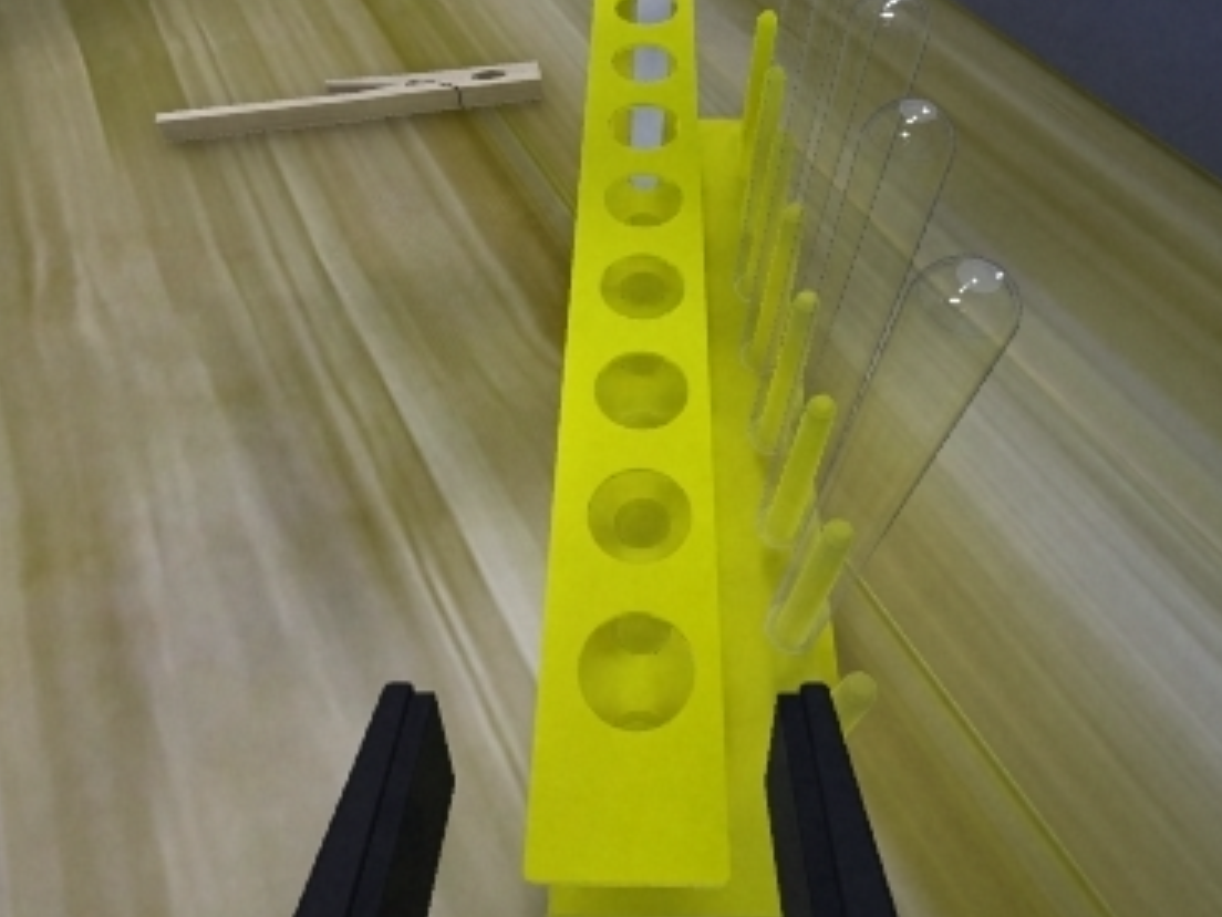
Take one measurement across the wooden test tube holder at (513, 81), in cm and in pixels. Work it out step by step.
True span ~ 17.4 cm
Edge pixels: (156, 121), (541, 78)
Span in pixels = sqrt((541 - 156)**2 + (121 - 78)**2) = 387 px
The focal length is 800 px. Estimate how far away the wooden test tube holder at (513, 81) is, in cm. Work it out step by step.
Distance = focal length * true span / span in pixels = 800 * 17.4 / 387 = 36.0 cm
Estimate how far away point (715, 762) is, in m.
0.140
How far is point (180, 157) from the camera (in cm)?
36.4
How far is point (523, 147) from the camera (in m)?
0.369
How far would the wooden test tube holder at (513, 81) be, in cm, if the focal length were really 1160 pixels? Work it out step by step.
Distance = focal length * true span / span in pixels = 1160 * 17.4 / 387 = 52.2 cm
